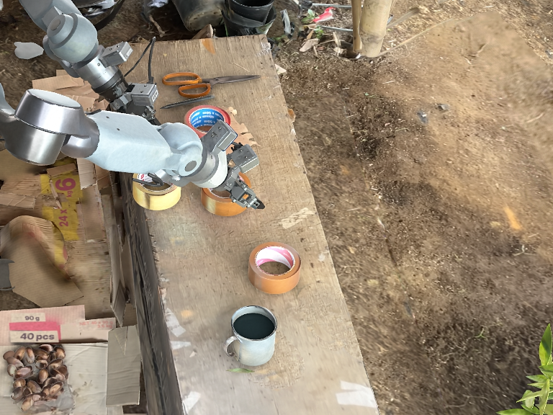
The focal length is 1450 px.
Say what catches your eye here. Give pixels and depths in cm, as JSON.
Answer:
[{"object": "orange-brown tape roll", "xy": [256, 275], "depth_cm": 285.9}, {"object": "metal mug", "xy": [261, 332], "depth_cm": 272.4}, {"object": "printed cardboard", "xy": [38, 328], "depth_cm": 311.1}]

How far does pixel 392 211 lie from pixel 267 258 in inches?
22.89

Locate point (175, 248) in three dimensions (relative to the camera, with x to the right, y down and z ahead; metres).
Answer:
(-0.206, 0.084, 2.948)

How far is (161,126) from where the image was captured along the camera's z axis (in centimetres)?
268.1

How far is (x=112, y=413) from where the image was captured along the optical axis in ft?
9.743

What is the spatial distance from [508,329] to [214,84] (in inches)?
34.03

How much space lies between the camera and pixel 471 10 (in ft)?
13.217

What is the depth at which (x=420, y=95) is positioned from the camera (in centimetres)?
373.2

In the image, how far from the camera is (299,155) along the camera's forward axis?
3168 millimetres

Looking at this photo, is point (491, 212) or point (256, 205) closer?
point (256, 205)

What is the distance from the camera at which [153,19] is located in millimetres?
3901

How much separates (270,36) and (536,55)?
71.8cm

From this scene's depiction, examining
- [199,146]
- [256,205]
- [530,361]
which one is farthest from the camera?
[530,361]

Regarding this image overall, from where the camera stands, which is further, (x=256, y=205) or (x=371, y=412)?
(x=256, y=205)

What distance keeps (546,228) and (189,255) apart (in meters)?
0.947

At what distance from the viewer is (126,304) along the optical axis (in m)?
3.052

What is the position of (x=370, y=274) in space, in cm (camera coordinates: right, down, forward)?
(21.3, 15.1, 328.3)

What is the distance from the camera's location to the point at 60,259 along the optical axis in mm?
3258
